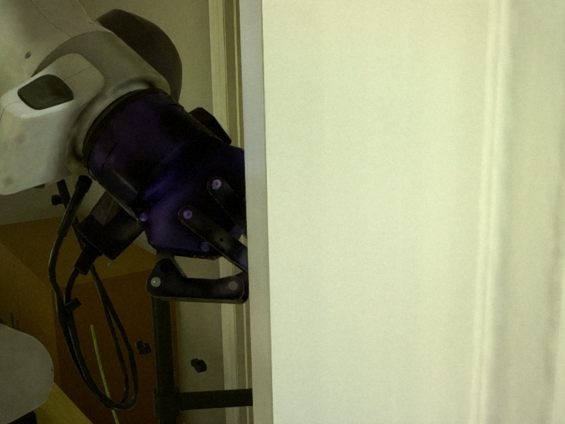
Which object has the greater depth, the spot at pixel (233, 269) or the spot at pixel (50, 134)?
spot at pixel (233, 269)
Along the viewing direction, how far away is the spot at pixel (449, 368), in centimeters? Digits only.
30.8
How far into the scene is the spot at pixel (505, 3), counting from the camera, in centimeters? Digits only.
28.5
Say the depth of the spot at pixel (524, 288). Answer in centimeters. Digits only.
31.9
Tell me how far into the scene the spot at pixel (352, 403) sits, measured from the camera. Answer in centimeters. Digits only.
29.8
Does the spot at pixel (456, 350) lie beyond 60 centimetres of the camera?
No.
